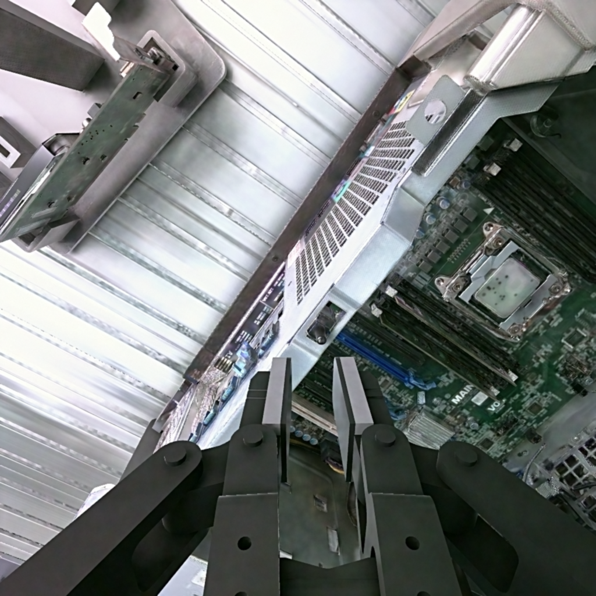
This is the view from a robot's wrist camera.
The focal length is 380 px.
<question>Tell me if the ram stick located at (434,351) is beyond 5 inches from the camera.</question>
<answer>yes</answer>
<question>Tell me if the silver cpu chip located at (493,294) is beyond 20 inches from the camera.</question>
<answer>no</answer>
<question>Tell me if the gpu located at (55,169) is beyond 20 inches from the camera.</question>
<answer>no</answer>
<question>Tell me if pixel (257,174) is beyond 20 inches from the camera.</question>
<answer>no</answer>
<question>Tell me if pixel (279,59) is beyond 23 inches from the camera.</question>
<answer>no</answer>
